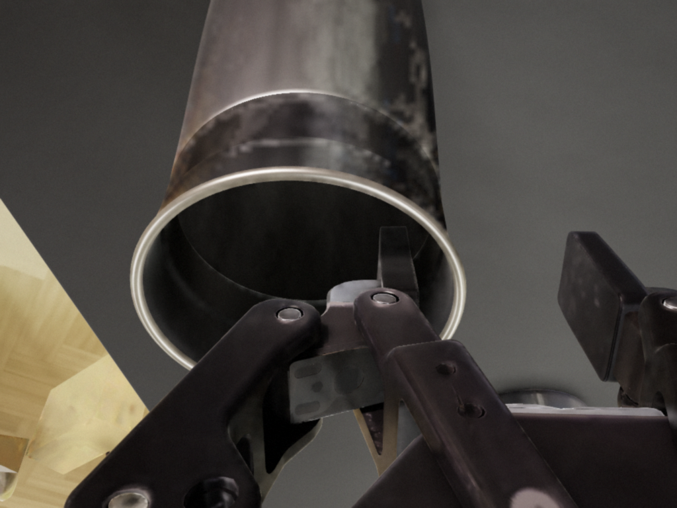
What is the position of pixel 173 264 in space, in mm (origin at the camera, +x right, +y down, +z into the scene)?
(-46, 3, 179)

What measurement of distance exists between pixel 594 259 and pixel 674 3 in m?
0.26

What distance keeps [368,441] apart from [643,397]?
50 mm

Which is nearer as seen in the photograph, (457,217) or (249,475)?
(249,475)

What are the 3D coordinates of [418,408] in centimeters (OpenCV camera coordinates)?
(1.1, 2.2, 8.9)

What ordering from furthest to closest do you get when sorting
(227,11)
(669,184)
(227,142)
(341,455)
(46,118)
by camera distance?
(341,455) → (669,184) → (46,118) → (227,11) → (227,142)

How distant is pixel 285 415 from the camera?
0.12m

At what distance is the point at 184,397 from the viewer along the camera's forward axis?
95 millimetres

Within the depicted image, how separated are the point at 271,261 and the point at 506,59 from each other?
0.21 metres

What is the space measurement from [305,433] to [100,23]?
11.84 inches

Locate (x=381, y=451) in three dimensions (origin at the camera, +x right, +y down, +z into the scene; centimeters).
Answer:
(0.8, 3.6, 11.6)

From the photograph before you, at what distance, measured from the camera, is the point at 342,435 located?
2.058 ft

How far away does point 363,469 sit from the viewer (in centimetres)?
67.3

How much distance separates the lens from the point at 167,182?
0.42 meters

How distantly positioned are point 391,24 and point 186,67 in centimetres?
19.5

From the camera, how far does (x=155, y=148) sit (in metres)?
0.40

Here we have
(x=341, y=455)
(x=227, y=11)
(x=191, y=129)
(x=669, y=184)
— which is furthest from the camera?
(x=341, y=455)

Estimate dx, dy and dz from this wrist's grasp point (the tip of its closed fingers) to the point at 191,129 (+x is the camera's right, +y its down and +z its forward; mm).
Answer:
(-77, -35, 1)

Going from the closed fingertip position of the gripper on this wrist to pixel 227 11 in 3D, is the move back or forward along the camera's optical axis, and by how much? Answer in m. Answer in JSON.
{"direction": "forward", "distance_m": 0.039}

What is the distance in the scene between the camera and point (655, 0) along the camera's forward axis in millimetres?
336

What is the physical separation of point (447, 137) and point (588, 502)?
0.33 metres

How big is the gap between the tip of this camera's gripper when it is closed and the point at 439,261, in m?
0.01

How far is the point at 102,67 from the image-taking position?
36.2 cm

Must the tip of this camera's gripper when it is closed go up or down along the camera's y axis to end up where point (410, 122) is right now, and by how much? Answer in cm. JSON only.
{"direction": "up", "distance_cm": 3.7}

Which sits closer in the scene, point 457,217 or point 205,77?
point 205,77

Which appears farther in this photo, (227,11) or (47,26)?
(47,26)

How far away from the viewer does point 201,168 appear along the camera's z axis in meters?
0.14
